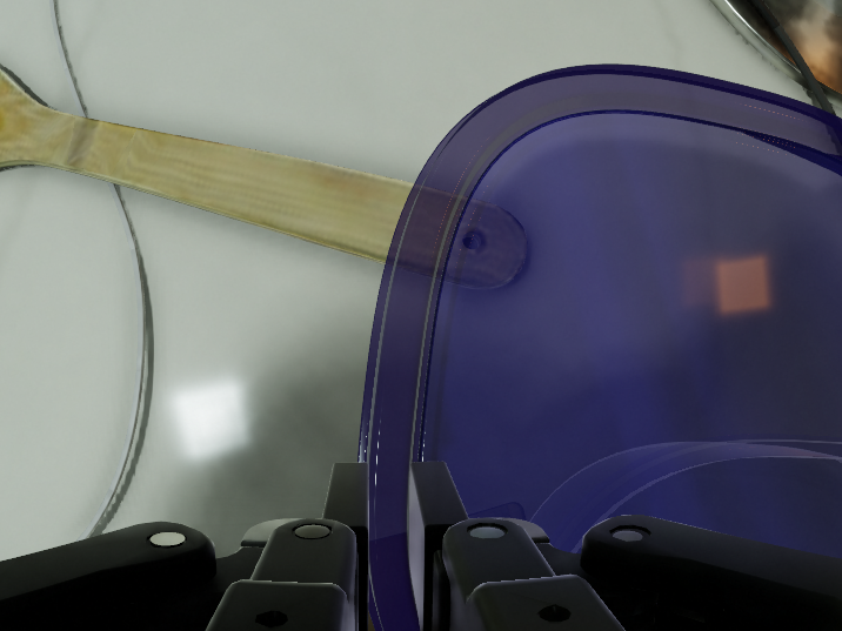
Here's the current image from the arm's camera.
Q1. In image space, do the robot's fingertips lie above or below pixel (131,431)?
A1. Below

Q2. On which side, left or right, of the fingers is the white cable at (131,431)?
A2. Left

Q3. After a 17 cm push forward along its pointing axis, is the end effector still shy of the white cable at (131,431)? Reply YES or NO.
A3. NO

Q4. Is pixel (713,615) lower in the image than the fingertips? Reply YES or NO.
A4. YES

